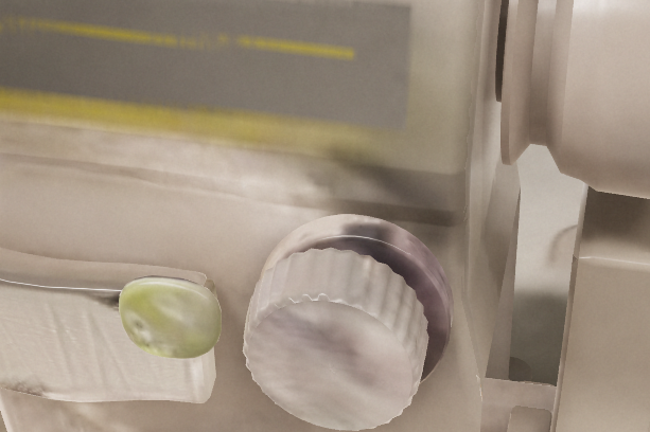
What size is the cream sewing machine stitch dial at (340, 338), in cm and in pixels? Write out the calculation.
Physical span ≈ 4.1 cm
Endpoints: (246, 315), (424, 360)
Apparent span = √((424 − 246)² + (360 − 315)²) = 184 px
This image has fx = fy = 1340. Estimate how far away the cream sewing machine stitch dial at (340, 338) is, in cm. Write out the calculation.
Distance = focal length × physical span ÷ apparent span = 1340 × 4.1 ÷ 184 = 29.9 cm
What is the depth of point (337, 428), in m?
0.31
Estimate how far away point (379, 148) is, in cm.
29.0
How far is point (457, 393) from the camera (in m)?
0.33
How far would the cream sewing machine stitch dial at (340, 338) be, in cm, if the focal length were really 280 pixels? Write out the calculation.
Distance = focal length × physical span ÷ apparent span = 280 × 4.1 ÷ 184 = 6.2 cm
